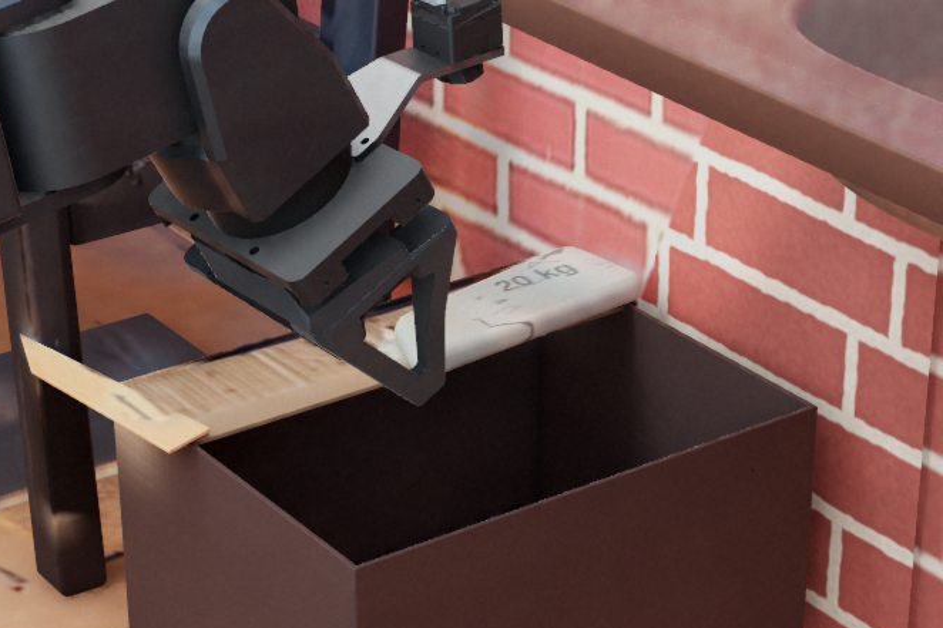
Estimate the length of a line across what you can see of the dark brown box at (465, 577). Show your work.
Physical size ≈ 63.3 cm
Edge pixels: (126, 595), (807, 560)
Size in the image = √((807 - 126)² + (595 - 560)²) = 682 px
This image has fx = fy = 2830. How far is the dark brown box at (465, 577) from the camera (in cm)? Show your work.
Distance from the camera = focal length · physical size / size in the image = 2830 · 63.3 / 682 = 262.7 cm
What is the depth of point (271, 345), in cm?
269.1
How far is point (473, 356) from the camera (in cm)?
261.9
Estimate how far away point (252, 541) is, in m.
2.452
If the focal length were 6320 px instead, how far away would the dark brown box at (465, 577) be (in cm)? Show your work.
Distance from the camera = focal length · physical size / size in the image = 6320 · 63.3 / 682 = 586.6 cm
